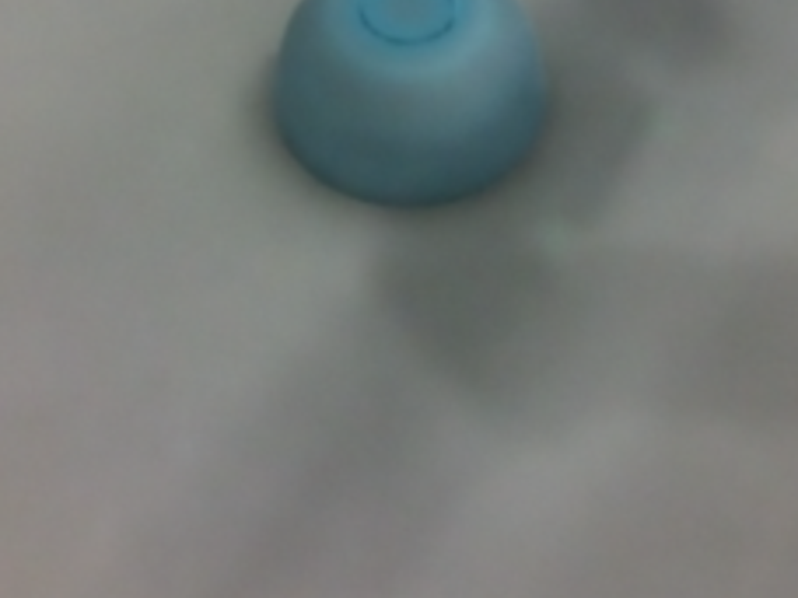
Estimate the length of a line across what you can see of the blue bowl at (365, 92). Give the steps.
True span ~ 14.1 cm
Edge pixels: (273, 78), (546, 78)
Span in the image = 546 - 273 = 273 px
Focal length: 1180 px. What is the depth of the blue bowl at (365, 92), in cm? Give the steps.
Depth = focal length * true span / span in the image = 1180 * 14.1 / 273 = 60.9 cm
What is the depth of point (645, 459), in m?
0.529
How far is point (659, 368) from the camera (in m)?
0.552
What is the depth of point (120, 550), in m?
0.526
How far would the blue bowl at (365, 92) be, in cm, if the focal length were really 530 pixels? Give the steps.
Depth = focal length * true span / span in the image = 530 * 14.1 / 273 = 27.4 cm
